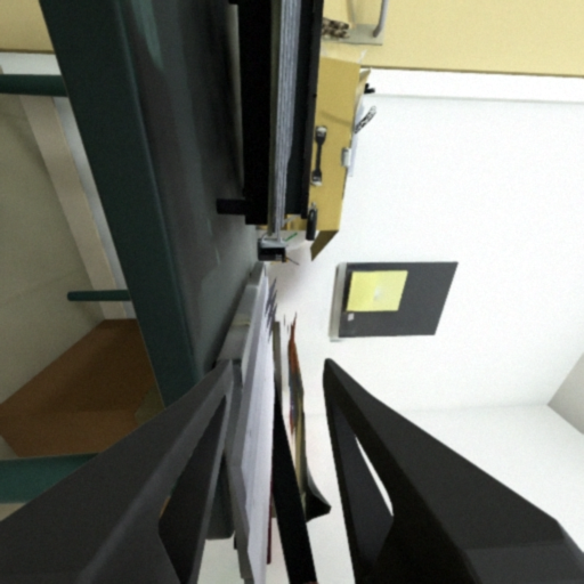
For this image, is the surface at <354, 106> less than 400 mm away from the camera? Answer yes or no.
no
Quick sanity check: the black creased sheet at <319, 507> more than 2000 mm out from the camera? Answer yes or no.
no
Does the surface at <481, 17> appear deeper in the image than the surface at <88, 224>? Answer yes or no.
no
